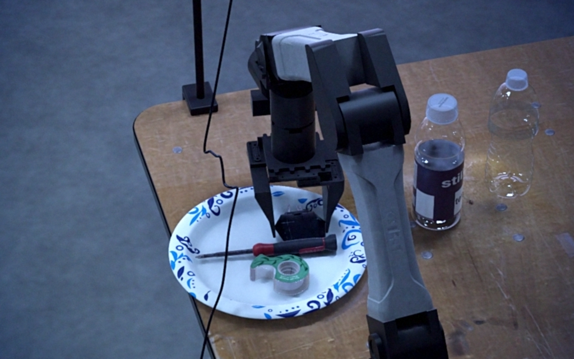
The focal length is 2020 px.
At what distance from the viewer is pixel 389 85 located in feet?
7.454

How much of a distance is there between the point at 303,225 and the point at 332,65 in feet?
1.312

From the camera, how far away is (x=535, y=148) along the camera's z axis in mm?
2783

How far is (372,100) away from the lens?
226.4cm

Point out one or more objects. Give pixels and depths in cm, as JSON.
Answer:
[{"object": "clear bottle", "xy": [446, 143], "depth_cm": 255.7}, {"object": "black cable", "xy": [221, 165], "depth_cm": 248.7}, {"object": "green tape dispenser", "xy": [282, 267], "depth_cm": 257.0}]

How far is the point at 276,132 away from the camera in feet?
8.413

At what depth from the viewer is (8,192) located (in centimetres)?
386.5

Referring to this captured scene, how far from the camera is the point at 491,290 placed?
2564 mm

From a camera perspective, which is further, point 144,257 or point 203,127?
point 144,257

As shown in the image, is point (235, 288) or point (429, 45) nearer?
point (235, 288)

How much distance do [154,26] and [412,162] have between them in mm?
1612

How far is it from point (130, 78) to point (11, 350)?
0.806m

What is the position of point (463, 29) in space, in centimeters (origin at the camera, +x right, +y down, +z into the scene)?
(37.3, -31.6, 426.7)

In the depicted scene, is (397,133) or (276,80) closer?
(397,133)

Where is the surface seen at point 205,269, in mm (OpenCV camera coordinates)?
(-105, 115, 2593)

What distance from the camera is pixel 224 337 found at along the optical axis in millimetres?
2500

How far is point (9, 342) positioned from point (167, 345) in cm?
27.7

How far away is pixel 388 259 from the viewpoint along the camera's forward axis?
228.5 centimetres
